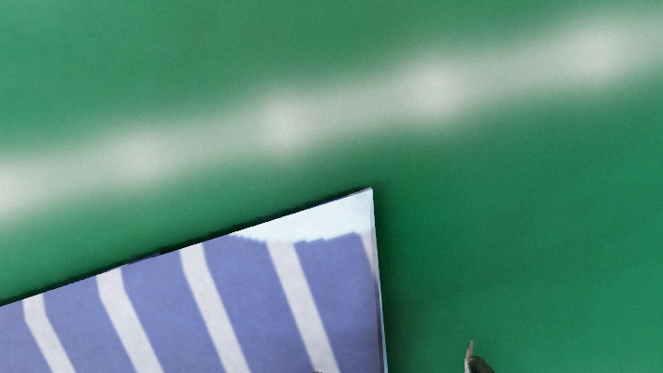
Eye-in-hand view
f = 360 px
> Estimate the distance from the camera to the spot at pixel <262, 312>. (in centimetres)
10.7 centimeters
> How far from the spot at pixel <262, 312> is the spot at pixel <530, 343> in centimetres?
8.6 centimeters
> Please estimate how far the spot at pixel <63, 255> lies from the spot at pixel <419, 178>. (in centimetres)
11.2 centimeters
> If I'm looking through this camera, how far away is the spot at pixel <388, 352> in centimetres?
12.0 centimeters
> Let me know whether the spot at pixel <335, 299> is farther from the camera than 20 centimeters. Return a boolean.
false
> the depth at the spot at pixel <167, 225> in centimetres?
11.2 centimeters
